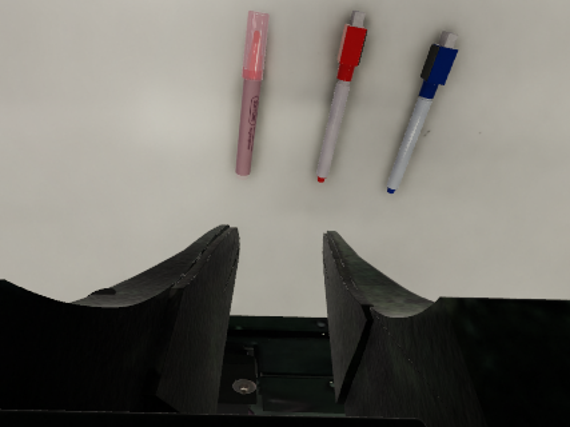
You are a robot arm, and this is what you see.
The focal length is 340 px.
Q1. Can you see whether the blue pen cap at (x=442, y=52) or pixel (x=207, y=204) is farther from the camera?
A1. pixel (x=207, y=204)

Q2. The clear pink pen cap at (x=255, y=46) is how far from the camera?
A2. I'd say 20.0 centimeters.

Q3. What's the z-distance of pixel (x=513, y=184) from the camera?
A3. About 26.5 centimeters from the camera.

